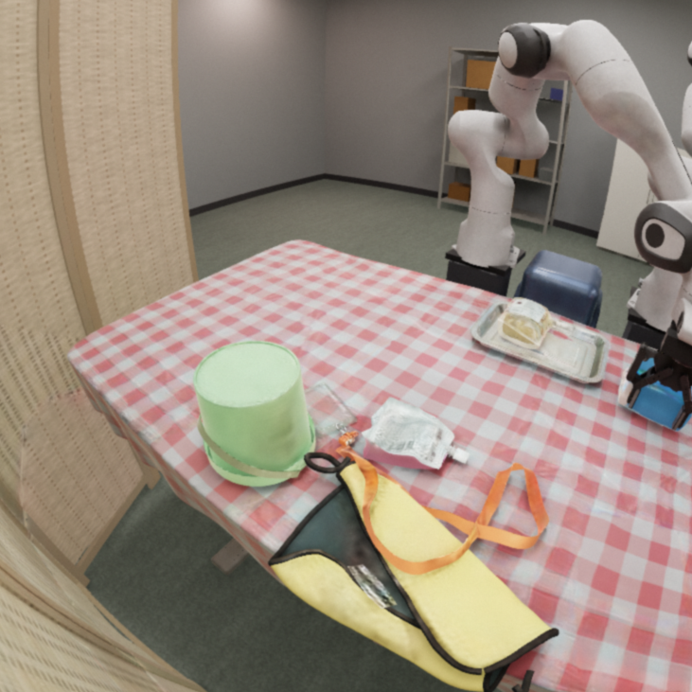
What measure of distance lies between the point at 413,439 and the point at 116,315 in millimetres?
922

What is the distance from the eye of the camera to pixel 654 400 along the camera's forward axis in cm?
50.5

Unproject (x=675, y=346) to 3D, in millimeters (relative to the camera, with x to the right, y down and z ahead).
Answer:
(405, 5, 388)

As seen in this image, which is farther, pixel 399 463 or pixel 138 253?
pixel 138 253

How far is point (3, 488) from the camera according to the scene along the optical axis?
65.8 centimetres

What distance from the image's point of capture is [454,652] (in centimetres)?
26.5

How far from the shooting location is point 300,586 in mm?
340

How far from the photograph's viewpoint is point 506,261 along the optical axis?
981 millimetres

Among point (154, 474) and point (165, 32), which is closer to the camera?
point (165, 32)

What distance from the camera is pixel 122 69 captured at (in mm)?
787

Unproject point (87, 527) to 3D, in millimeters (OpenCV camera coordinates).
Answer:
(-765, 544, 961)

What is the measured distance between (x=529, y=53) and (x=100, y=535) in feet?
5.133

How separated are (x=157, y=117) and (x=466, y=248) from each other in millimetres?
967

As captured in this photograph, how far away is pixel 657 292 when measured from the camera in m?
0.730

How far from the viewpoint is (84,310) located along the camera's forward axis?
0.892 metres

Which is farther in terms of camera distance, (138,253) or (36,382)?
(138,253)

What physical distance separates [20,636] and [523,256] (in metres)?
1.273
